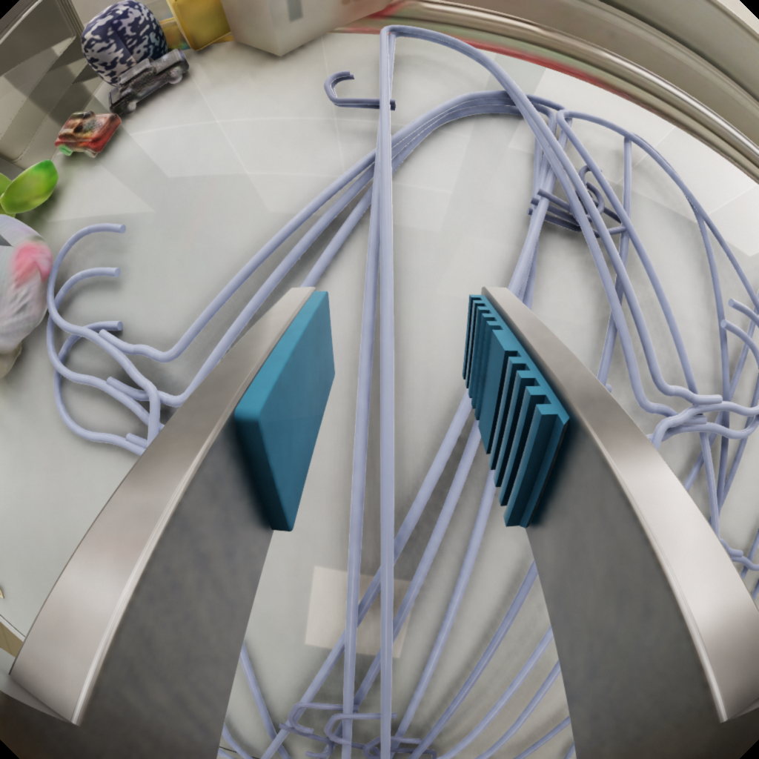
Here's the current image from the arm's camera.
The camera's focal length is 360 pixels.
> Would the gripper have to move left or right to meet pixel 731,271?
right
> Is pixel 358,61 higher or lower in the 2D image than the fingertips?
higher
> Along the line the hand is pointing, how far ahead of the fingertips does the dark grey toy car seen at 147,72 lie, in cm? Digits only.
14.2
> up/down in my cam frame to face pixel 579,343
down
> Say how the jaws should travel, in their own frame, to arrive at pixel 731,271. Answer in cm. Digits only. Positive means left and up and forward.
-22.6, 1.8, 9.9
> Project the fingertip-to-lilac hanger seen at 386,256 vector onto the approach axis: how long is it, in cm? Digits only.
6.0
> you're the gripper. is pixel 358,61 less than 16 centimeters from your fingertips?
no
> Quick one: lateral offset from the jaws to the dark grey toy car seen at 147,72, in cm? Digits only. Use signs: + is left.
16.4
